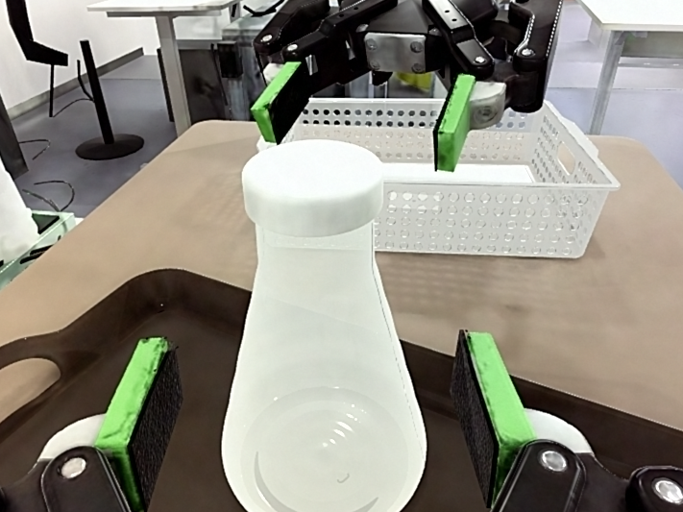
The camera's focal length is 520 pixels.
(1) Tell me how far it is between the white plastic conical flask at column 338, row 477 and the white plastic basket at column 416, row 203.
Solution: 9.8 inches
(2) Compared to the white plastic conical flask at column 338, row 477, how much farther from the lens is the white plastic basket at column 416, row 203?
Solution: 7.8 inches
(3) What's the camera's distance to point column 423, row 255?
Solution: 18.0 inches
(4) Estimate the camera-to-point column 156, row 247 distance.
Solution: 18.5 inches
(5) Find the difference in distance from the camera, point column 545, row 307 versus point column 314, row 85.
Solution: 5.1 inches
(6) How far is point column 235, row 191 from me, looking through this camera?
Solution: 22.1 inches
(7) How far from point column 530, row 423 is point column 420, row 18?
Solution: 8.0 inches
